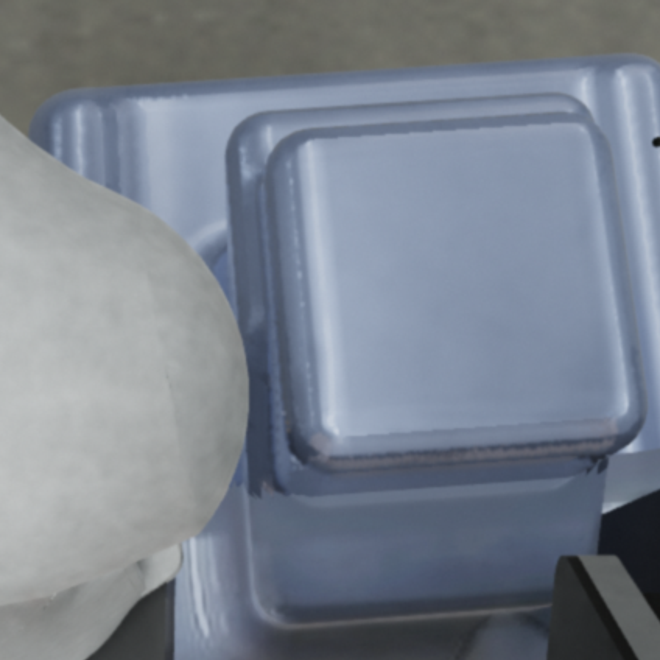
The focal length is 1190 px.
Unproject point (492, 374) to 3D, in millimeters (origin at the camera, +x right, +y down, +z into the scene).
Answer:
(90, 25, 666)

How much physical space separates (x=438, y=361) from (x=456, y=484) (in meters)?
0.119

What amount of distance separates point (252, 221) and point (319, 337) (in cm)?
12.9

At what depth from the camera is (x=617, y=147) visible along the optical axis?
1124mm

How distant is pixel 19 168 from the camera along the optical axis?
0.936 feet

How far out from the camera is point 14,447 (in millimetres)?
270

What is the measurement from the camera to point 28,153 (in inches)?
11.59

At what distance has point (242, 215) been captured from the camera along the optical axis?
0.772 meters

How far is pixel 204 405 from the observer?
0.291 meters

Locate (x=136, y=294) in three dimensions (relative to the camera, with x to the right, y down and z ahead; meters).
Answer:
(-0.046, -0.008, 0.283)

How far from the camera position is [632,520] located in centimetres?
93.2

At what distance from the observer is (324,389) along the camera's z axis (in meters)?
0.657

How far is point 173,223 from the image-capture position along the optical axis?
3.562ft

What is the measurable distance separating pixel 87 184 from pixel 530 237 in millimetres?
423

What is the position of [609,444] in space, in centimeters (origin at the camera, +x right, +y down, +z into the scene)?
(15.6, 6.5, 67.6)
